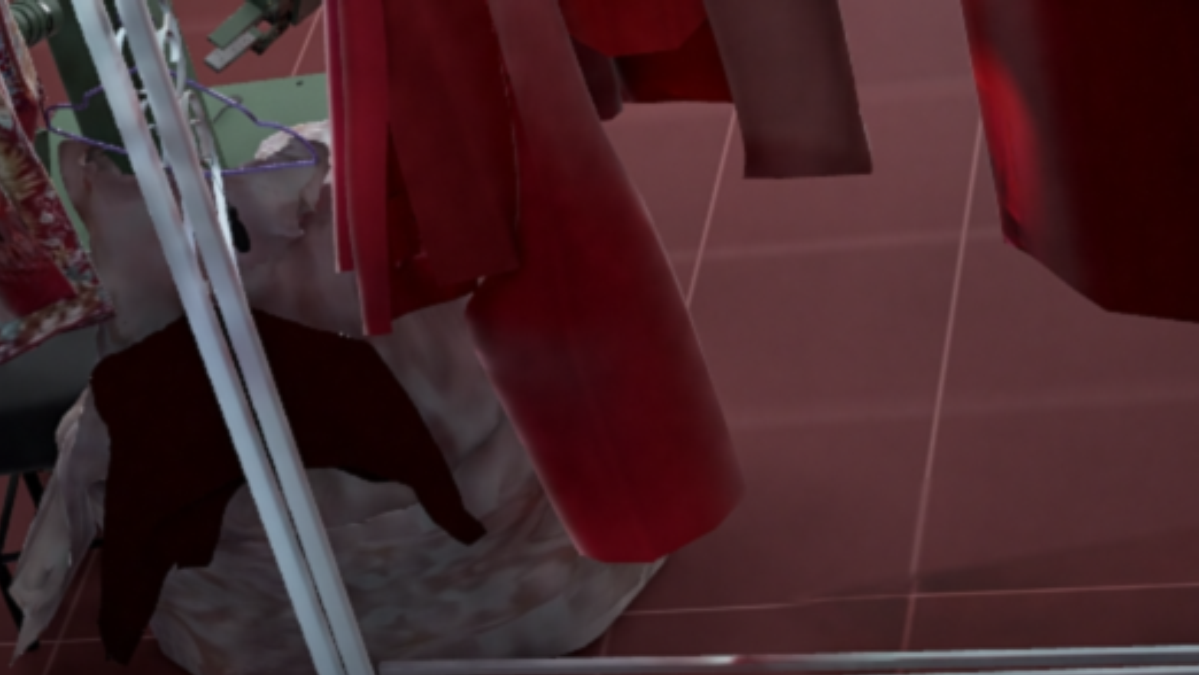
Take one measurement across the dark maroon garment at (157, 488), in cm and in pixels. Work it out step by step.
True size ≈ 16.9 cm
Endpoints: (105, 490), (240, 486)
Size in the image = √((240 − 105)² + (490 − 486)²) = 135 px
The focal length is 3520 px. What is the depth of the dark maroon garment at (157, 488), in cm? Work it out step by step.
Depth = focal length × true size / size in the image = 3520 × 16.9 / 135 = 440.7 cm
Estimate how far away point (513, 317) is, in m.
3.932
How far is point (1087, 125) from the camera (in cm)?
372.0
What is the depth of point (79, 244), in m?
3.991
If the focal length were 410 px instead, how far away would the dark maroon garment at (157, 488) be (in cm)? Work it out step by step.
Depth = focal length × true size / size in the image = 410 × 16.9 / 135 = 51.3 cm
